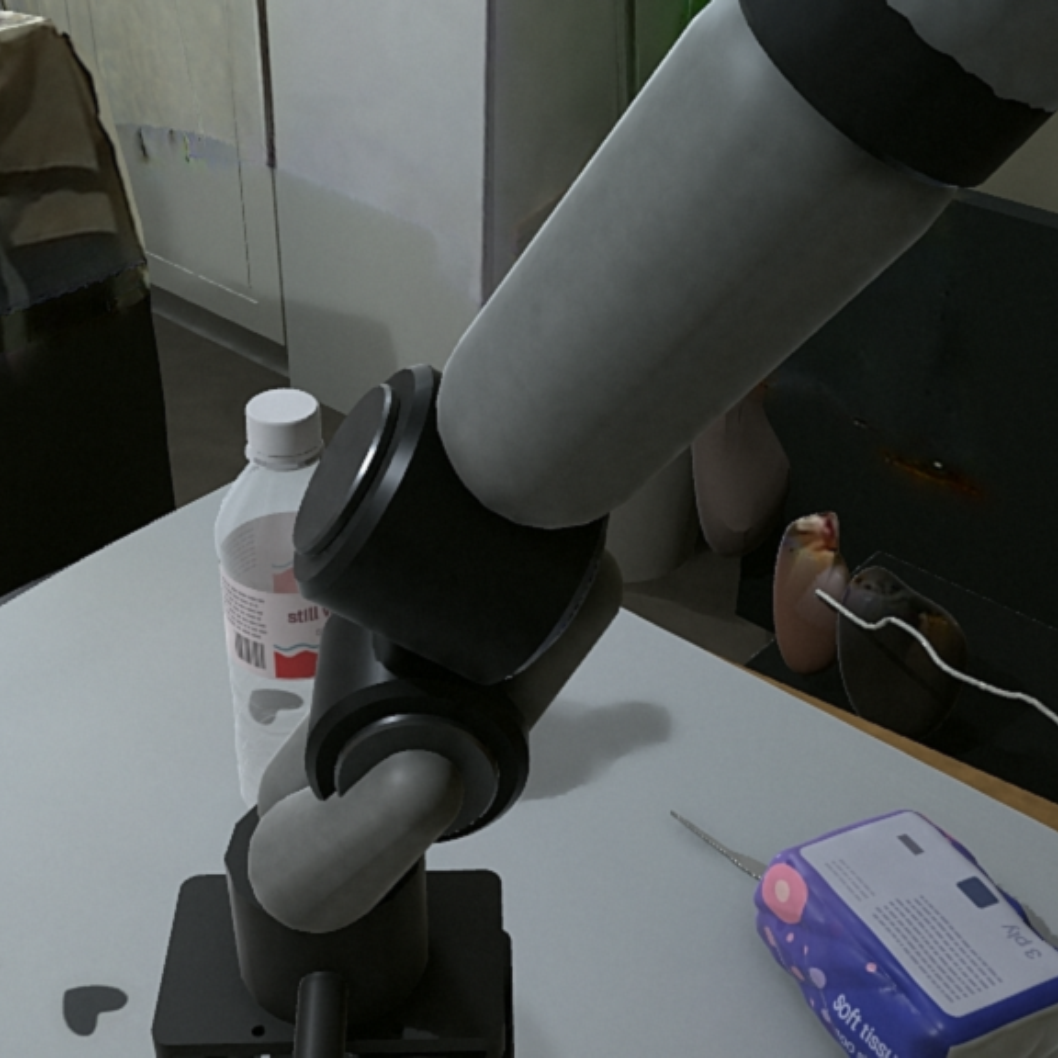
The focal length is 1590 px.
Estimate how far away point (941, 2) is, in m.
0.261
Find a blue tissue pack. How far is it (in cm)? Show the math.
Position in the image: (884, 965)
Edge pixels: (835, 1039), (997, 885)
Apparent span = sqrt((997 - 835)^2 + (1039 - 885)^2) = 224 px
True span: about 9.5 cm
Distance = focal length * true span / apparent span = 1590 * 9.5 / 224 = 67.4 cm
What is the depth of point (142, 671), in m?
0.853
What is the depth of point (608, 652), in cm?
88.1
